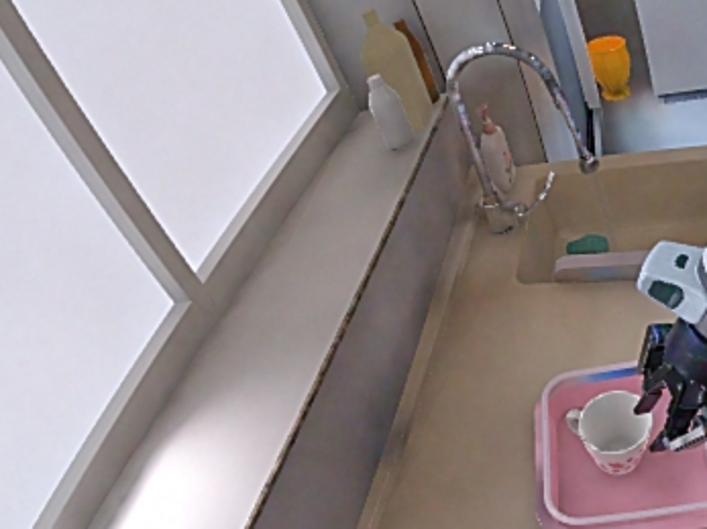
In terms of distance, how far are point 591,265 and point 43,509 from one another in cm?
88.2

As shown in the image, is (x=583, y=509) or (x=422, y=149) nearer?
(x=583, y=509)

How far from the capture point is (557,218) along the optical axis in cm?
126.7

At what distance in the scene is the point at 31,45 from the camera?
637 mm

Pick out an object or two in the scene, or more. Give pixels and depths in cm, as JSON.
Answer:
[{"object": "beige-yellow bottle", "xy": [410, 88], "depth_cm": 112.8}, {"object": "chrome tap", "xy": [512, 216], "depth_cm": 108.4}, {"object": "white mug", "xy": [600, 432], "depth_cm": 68.2}]

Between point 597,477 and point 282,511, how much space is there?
1.297 feet

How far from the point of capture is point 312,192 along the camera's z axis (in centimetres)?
114.2

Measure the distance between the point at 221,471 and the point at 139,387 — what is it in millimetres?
192

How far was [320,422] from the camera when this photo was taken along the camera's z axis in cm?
69.7

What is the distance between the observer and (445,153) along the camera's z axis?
1.200m

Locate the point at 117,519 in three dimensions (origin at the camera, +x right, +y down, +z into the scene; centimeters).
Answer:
(-28.9, 31.2, 63.0)

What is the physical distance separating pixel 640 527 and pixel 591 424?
151 millimetres

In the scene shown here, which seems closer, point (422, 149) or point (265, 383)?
point (265, 383)

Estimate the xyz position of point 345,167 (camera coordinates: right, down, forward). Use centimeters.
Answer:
(-1.6, -19.6, 117.3)

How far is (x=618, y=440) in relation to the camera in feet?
2.244

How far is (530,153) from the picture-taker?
1295 millimetres

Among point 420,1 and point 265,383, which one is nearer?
point 265,383

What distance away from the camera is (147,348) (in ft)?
2.639
